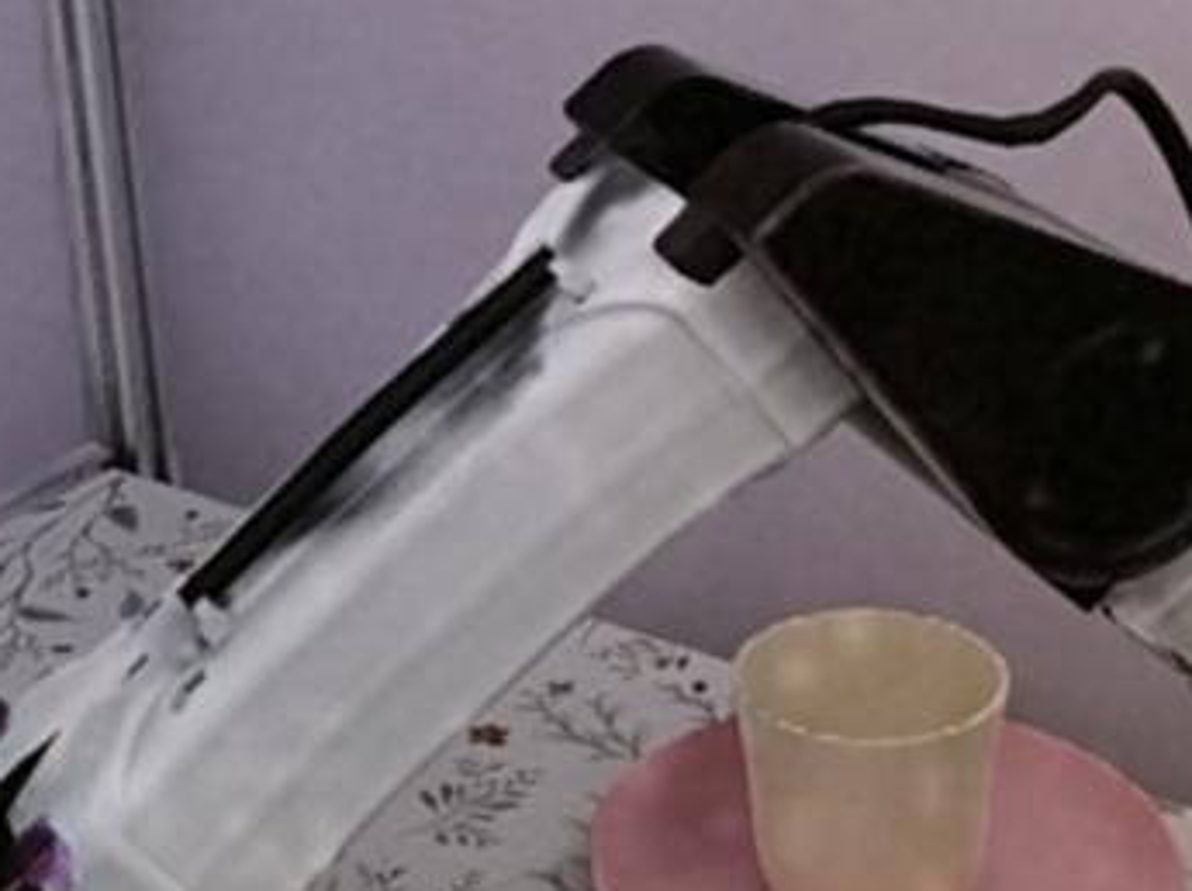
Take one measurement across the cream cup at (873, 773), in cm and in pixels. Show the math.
True size ≈ 7.8 cm
Endpoints: (749, 773), (990, 773)
Size in pixels = 990 − 749 = 241 px
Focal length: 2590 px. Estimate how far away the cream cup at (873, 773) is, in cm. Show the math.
Depth = focal length × true size / size in pixels = 2590 × 7.8 / 241 = 83.8 cm
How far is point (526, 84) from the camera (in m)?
1.119
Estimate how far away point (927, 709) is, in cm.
90.5
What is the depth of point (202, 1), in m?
1.247
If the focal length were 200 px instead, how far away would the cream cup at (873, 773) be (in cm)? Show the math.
Depth = focal length × true size / size in pixels = 200 × 7.8 / 241 = 6.5 cm
